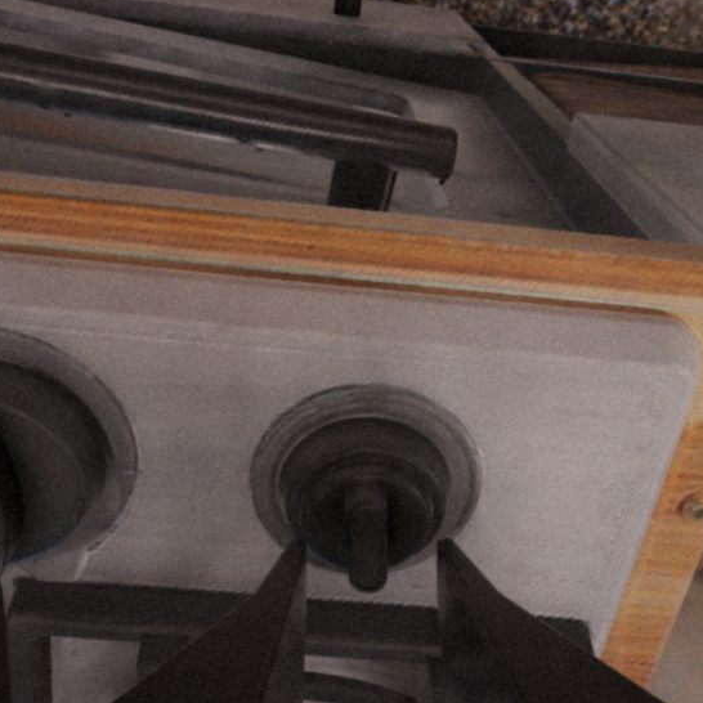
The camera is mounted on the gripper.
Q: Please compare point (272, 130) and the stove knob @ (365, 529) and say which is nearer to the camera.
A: The stove knob @ (365, 529) is the nearer one.
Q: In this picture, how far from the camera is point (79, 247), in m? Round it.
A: Looks like 0.17 m.
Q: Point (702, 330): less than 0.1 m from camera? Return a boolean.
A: false
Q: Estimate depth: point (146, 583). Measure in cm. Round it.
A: Estimated at 20 cm.
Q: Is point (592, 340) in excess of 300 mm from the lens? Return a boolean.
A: false
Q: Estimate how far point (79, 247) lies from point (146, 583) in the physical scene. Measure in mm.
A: My estimate is 80 mm.
